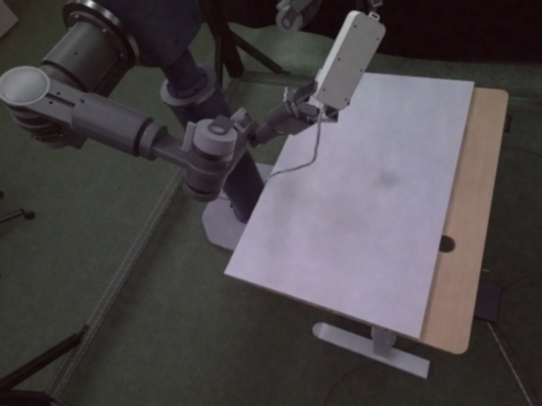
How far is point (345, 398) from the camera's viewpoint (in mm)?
1313

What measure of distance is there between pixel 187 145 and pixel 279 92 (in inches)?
64.93

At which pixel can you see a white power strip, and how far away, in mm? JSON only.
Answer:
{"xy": [347, 69], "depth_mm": 662}

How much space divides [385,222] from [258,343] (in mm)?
837

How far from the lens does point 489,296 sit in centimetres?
134.1

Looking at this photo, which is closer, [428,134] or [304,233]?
[304,233]

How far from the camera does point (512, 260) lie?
1415 mm

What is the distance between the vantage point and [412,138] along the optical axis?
41.24 inches

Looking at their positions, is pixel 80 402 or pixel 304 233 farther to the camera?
pixel 80 402

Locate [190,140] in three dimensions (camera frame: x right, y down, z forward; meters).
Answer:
(-0.148, -0.114, 0.660)

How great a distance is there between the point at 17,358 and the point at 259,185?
1.419 meters

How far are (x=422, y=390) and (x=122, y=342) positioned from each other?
4.120 ft

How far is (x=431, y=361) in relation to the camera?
4.290ft

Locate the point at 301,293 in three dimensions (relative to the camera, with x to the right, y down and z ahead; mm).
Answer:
(77, 224, 895)

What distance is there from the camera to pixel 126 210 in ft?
6.607

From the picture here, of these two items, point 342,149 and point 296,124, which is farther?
point 342,149

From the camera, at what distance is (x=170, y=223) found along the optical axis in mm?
1895

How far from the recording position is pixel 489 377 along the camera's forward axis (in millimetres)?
1244
